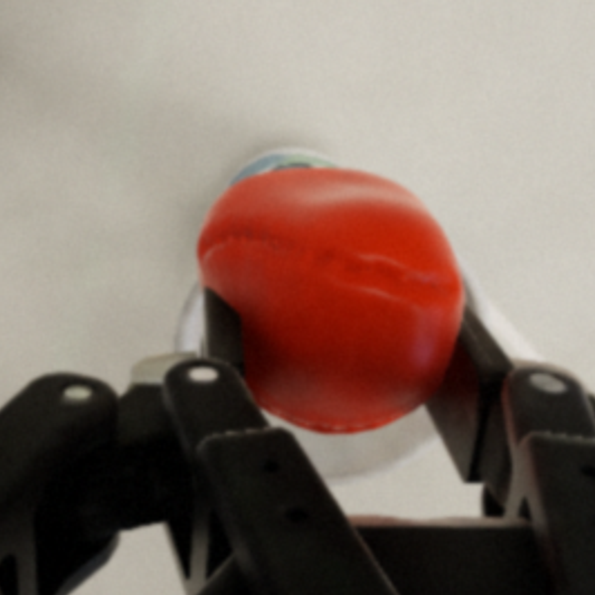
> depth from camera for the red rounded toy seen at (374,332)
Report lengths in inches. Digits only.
5.3
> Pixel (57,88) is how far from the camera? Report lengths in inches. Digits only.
11.9
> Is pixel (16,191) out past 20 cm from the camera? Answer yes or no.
yes
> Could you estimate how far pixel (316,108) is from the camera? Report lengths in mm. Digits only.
317
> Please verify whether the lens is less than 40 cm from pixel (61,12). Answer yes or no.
yes
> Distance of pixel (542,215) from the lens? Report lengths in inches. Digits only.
13.7
